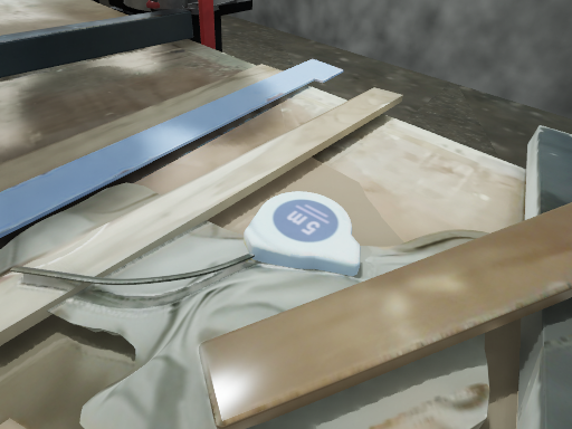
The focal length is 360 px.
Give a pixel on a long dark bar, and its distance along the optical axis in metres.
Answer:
(162,24), 0.504 metres

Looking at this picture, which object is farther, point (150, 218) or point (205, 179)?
point (205, 179)

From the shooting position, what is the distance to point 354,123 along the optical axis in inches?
13.21

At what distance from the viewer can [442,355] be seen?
0.515 ft

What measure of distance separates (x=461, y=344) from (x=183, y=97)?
33.2cm

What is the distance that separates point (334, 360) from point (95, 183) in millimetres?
205

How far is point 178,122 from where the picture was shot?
1.073 feet

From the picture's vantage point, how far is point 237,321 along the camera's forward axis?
0.153 meters

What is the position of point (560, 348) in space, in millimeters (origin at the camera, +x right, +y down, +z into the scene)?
(119, 58, 157)

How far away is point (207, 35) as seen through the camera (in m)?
0.564

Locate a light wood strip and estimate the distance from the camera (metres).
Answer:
(153,215), 0.226 metres

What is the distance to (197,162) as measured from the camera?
0.972 ft

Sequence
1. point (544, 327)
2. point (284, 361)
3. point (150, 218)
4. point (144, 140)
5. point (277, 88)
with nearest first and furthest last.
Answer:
point (284, 361) → point (544, 327) → point (150, 218) → point (144, 140) → point (277, 88)

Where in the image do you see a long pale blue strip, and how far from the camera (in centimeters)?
[139,148], 29.0 centimeters

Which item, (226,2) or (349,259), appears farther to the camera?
(226,2)

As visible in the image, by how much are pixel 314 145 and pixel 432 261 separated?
15.8cm

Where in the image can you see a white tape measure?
(324, 229)

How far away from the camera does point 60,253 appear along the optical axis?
200 millimetres

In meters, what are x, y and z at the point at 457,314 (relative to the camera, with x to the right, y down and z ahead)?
(0.071, 0.041, 0.151)

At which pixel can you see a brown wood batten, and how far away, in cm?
(470, 273), 16.6 cm

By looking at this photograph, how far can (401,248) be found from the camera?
22.0 cm

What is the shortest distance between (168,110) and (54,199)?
0.151 meters
